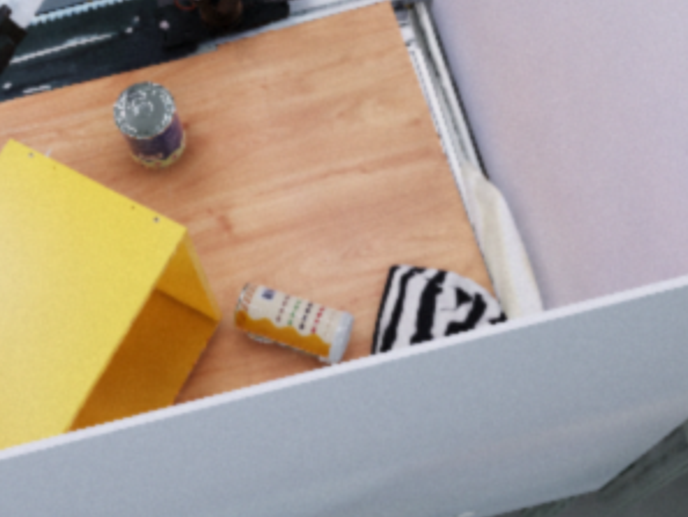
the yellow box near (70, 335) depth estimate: 1.25 m.
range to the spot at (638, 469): 1.93 m.
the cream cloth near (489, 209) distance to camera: 1.60 m.
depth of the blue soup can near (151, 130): 1.59 m.
